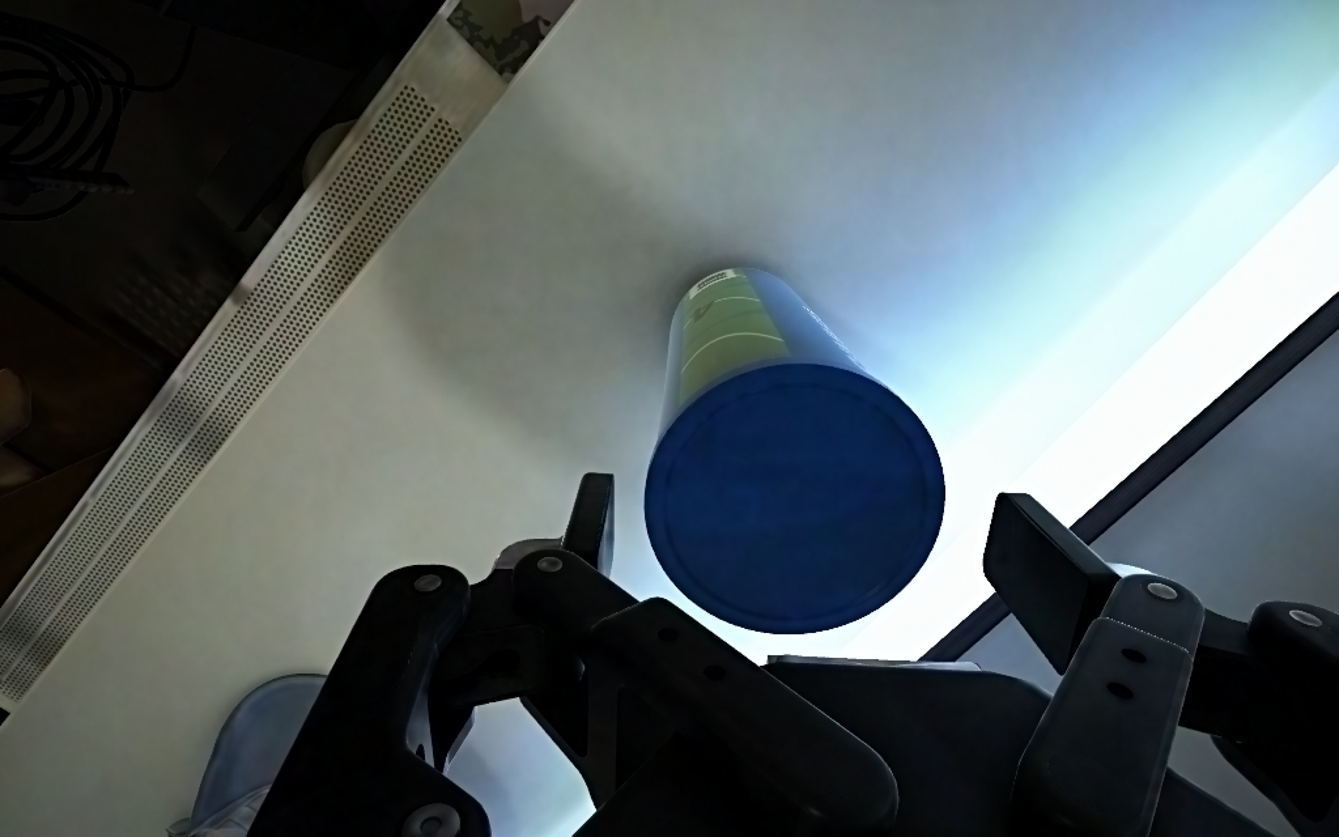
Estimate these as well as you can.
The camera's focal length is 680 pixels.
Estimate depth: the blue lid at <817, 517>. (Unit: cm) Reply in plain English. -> The camera is 17.4 centimeters from the blue lid at <817, 517>.
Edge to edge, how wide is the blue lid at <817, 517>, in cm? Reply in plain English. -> roughly 7.5 centimeters
